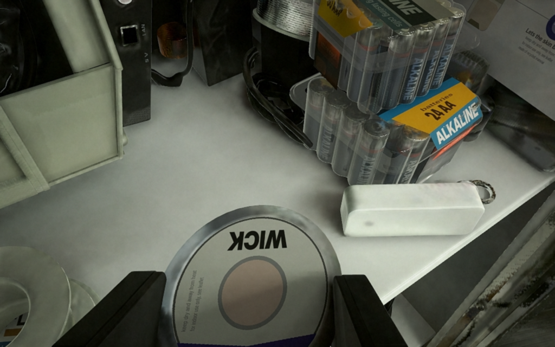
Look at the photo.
Out of the grey bin at (77, 104) and the white rounded block at (401, 216), closest to the camera is the grey bin.
Of the two, the black cord at (262, 79) and point (110, 99), the farther is the black cord at (262, 79).
Checking point (181, 129) against point (66, 258), the farther from the camera turns out to be point (181, 129).
